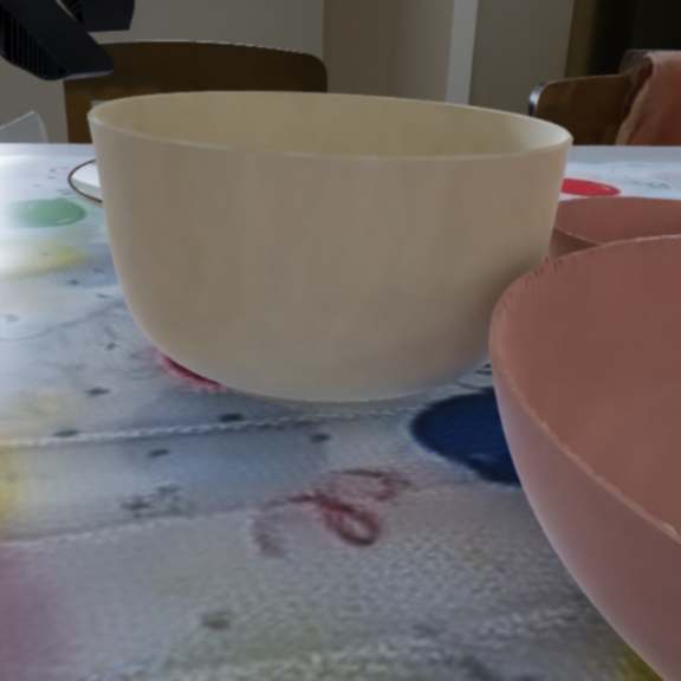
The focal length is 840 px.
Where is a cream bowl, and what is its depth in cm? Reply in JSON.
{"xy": [255, 187], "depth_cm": 14.5}
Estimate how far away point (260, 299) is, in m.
0.154
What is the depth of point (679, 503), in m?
0.147
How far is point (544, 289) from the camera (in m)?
0.166
